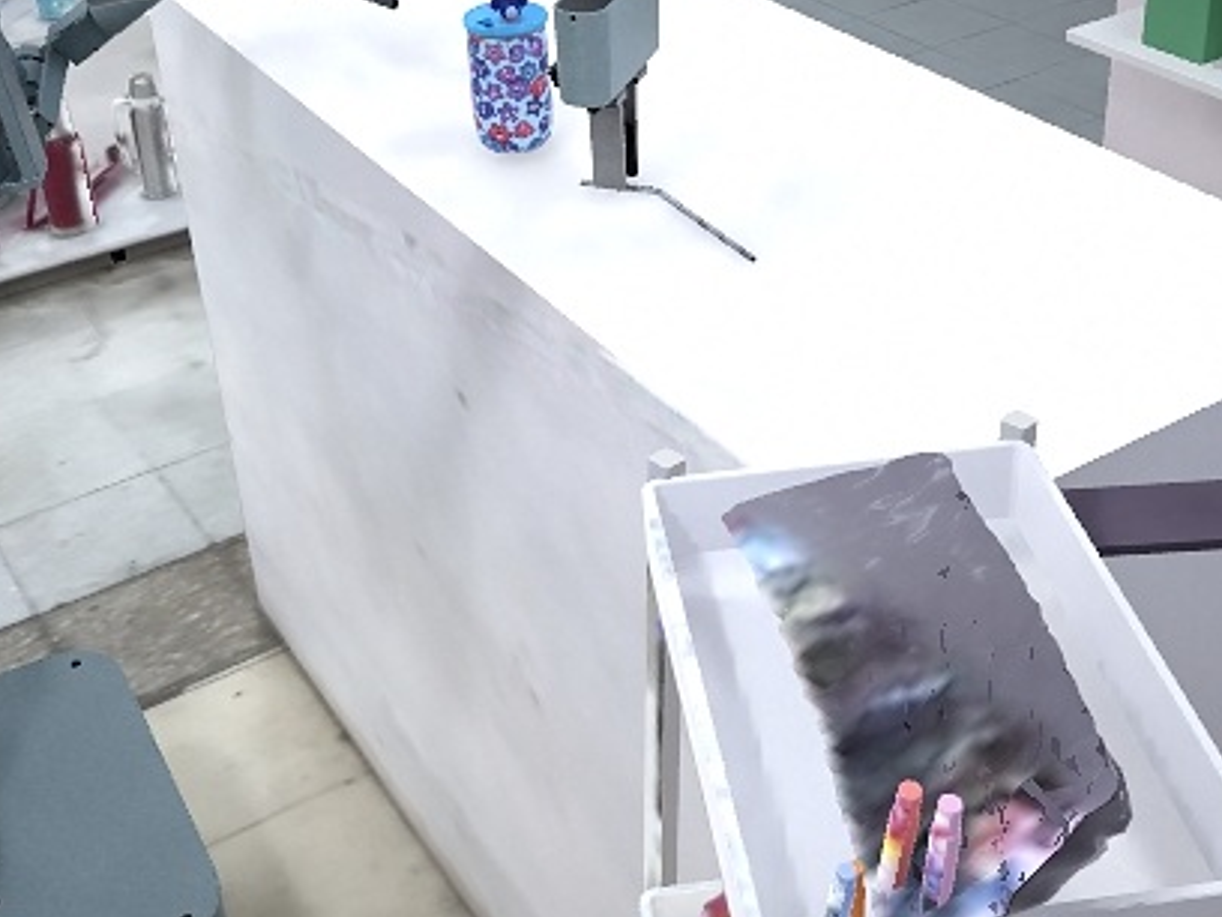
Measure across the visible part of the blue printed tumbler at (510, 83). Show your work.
True size ≈ 11.2 cm
Edge pixels: (508, 36), (513, 152)
Apparent size = √((513 - 508)² + (152 - 36)²) = 116 px
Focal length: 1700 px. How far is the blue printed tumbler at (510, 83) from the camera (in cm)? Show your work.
Depth = focal length · true size / apparent size = 1700 · 11.2 / 116 = 164.1 cm
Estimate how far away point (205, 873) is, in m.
1.701
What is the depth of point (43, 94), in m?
1.854
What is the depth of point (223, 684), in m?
2.465
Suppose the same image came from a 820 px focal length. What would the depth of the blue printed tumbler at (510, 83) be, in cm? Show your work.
Depth = focal length · true size / apparent size = 820 · 11.2 / 116 = 79.2 cm
